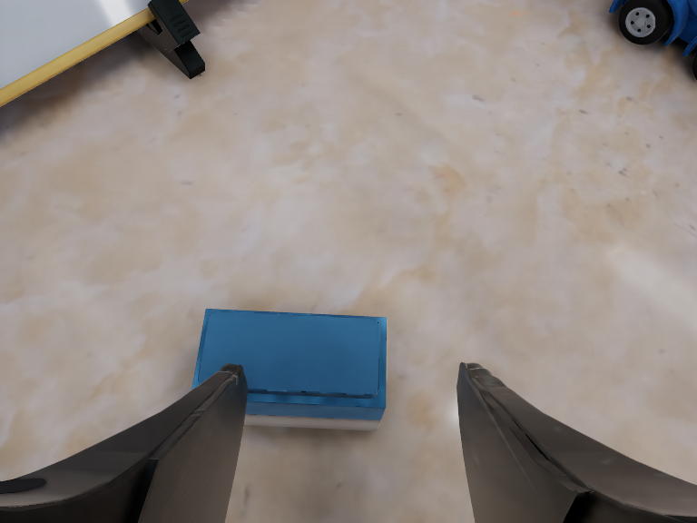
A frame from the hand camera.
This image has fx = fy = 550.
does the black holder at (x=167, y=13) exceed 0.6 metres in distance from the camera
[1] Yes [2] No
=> [2] No
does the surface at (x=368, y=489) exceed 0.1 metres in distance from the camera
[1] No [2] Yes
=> [2] Yes
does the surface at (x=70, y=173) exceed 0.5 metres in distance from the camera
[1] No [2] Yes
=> [1] No
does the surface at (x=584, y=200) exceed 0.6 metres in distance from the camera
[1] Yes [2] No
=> [2] No
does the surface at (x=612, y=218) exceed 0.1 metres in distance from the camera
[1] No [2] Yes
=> [2] Yes
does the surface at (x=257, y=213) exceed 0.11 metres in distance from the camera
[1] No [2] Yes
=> [2] Yes
